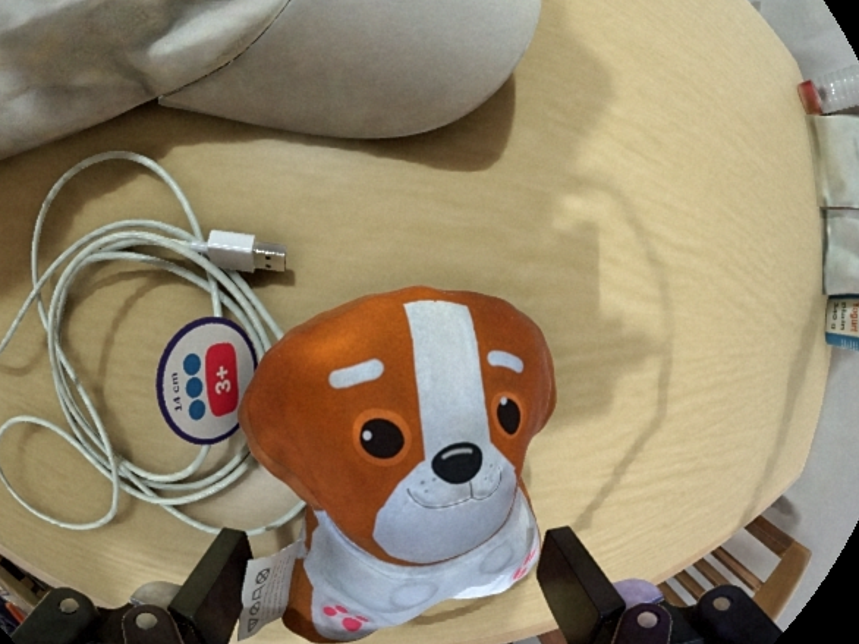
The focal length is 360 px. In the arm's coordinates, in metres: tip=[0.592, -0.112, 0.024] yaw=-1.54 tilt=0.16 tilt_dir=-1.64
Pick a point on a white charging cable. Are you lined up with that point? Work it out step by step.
White charging cable: pixel (219, 248)
Where the gripper would land: (382, 483)
Error right in the image ≈ -0.054 m
Error up in the image ≈ 0.092 m
Image right, in the arm's axes = (cos(yaw), sin(yaw)) = (cos(-1.54), sin(-1.54)) = (0.031, -1.000)
Image up, in the arm's axes = (-sin(yaw), cos(yaw)) = (1.000, 0.031)
Move = error right × image right + error up × image up = -0.054 × (0.031, -1.000) + 0.092 × (1.000, 0.031) = (0.090, 0.057) m
Target = tip + move = (0.592, -0.112) + (0.090, 0.057) = (0.682, -0.055) m
Length of the move = √(0.090² + 0.057²) = 0.107 m
Lined up (within 0.02 m)? 0.107 ≥ 0.02, so no
